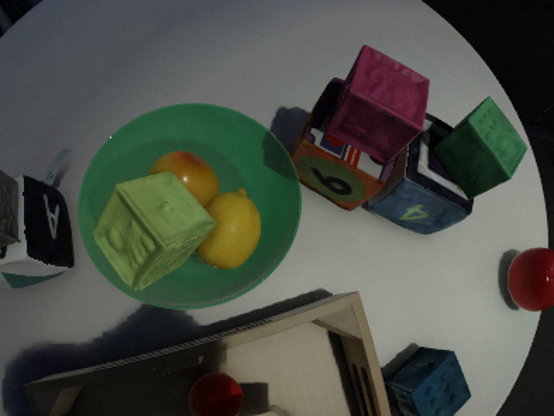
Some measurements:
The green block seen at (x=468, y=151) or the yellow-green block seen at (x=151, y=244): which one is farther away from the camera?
The green block

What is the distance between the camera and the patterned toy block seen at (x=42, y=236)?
Roughly 198 millimetres

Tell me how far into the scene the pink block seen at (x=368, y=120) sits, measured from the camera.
Roughly 207 millimetres

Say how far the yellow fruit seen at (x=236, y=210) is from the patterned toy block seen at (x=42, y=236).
Roughly 155 millimetres

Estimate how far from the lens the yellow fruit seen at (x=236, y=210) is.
Roughly 229 millimetres

